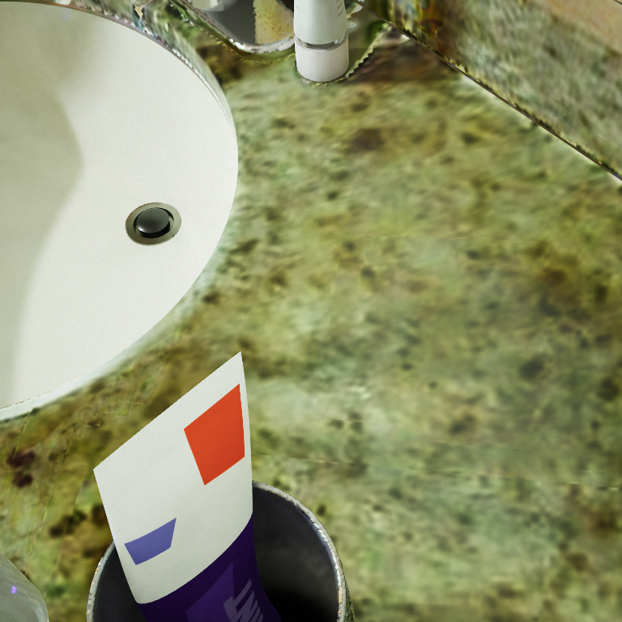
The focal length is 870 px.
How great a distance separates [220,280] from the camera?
0.474 meters

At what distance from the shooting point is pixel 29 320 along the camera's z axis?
0.658 metres

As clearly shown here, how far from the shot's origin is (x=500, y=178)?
1.657 ft

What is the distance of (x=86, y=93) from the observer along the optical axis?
2.397 feet

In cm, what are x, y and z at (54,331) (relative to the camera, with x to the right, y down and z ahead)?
(-19.2, 1.5, 65.0)

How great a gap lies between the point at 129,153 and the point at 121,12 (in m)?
0.126

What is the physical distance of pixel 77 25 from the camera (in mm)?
693

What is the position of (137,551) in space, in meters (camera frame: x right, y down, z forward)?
(-0.054, 0.075, 0.271)

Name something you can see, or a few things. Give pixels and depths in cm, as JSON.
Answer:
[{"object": "toothpaste tube", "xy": [188, 569], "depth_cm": 27.7}]

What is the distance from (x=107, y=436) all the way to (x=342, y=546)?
0.126m

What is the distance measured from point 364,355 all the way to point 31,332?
31.6 centimetres

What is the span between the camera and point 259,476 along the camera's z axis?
40.5 centimetres

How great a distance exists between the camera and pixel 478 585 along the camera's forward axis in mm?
369

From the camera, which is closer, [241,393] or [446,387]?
[241,393]

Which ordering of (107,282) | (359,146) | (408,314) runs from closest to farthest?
(408,314), (359,146), (107,282)

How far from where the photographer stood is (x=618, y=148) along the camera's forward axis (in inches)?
19.25

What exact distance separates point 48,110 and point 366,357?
0.442 meters

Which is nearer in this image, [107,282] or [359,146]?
[359,146]
